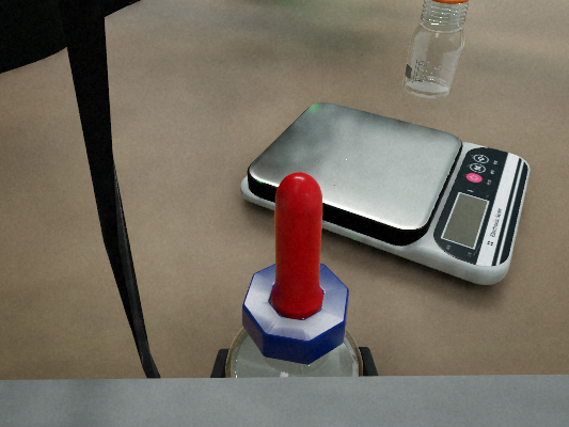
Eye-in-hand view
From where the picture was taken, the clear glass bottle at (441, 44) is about four hundred thirty-five millimetres away.
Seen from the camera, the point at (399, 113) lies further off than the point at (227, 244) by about one hundred thirty-six millimetres.
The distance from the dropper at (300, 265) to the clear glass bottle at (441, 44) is three hundred ninety millimetres.
